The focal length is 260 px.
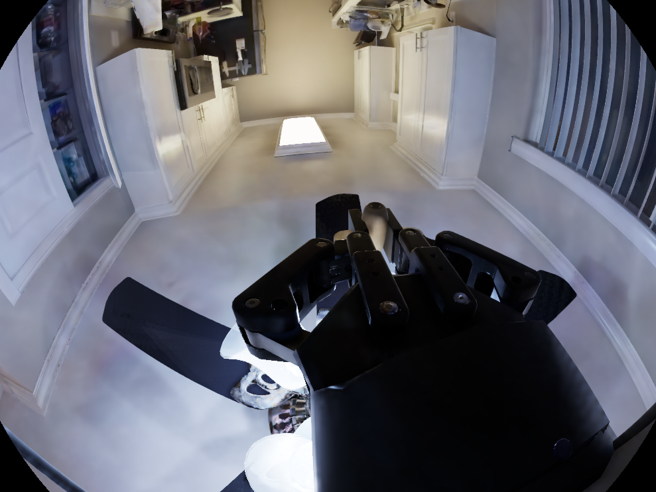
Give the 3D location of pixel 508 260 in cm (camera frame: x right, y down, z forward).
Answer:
(8.3, 0.7, 9.8)

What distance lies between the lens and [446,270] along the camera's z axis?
9.0cm

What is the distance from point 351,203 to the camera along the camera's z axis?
79.2cm

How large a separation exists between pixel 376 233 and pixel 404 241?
2.8 cm

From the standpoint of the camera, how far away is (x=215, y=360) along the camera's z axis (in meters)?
0.415

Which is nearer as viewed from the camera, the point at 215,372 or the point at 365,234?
the point at 365,234

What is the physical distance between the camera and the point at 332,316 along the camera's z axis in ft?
0.269

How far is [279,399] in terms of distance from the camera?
0.367m

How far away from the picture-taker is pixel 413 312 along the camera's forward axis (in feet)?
0.265

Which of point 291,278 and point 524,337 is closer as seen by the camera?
point 524,337

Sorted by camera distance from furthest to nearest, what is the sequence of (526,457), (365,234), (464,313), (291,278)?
(365,234) → (291,278) → (464,313) → (526,457)

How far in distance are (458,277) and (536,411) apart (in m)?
0.065

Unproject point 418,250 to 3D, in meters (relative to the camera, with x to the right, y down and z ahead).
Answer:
(0.038, 0.002, 0.103)

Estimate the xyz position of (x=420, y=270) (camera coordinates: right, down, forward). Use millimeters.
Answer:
(37, 10, 98)

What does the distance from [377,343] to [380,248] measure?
0.092 metres

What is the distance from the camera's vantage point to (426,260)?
9.6 centimetres

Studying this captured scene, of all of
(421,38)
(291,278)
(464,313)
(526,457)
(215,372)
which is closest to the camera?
(526,457)

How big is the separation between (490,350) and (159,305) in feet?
2.040

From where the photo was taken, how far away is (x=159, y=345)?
0.427m

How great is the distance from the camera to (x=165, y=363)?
0.404 m

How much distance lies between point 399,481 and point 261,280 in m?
0.082

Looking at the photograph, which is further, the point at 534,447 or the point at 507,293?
the point at 507,293
